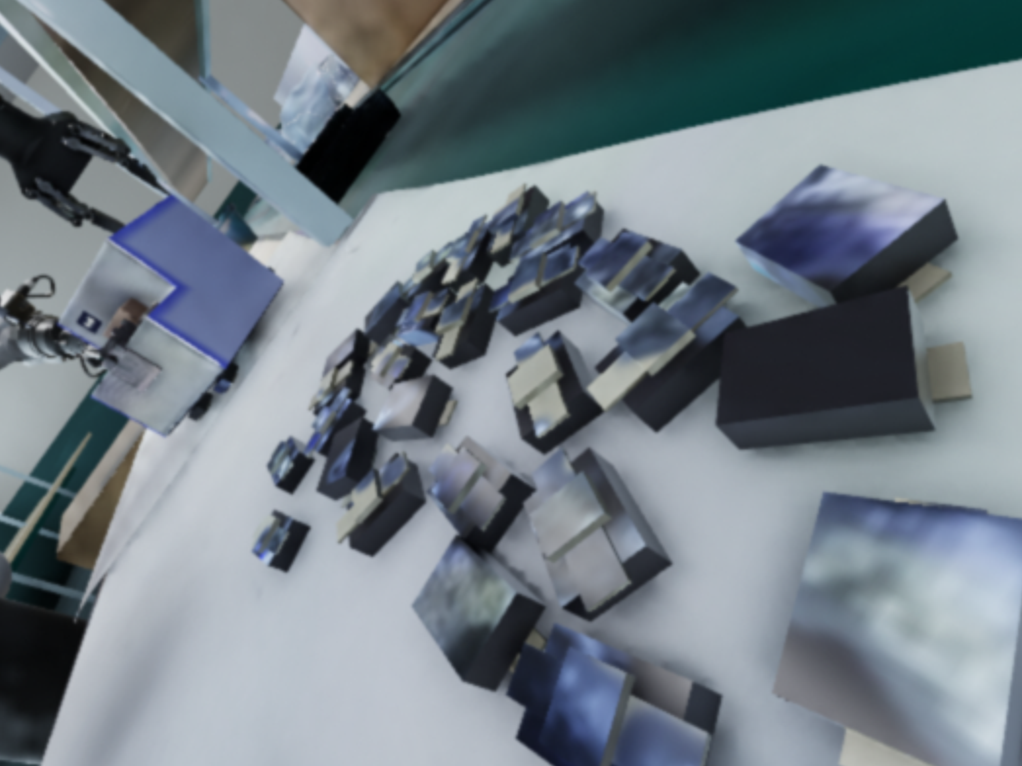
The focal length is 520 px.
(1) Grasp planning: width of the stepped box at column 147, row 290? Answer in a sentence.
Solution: I'd say 15.4 centimetres.
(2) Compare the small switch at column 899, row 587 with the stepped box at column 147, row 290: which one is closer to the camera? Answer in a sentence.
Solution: Pretty sure it's the small switch.
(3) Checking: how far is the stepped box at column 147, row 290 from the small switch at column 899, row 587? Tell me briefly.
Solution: About 56.6 centimetres.
